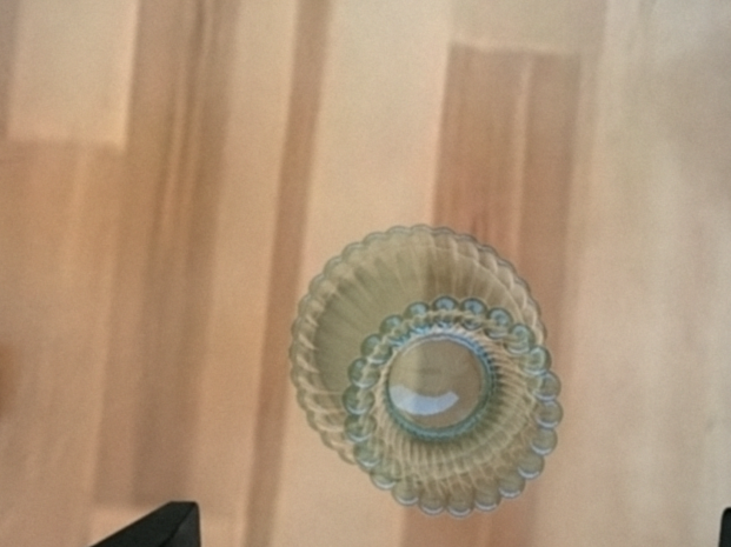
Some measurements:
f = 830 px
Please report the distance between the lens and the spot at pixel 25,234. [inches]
9.0 in.

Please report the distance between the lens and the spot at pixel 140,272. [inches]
9.1 in.

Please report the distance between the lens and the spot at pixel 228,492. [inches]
9.1 in.

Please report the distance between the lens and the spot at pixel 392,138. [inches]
9.1 in.

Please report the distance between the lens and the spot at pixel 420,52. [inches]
9.1 in.

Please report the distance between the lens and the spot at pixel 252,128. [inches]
9.1 in.

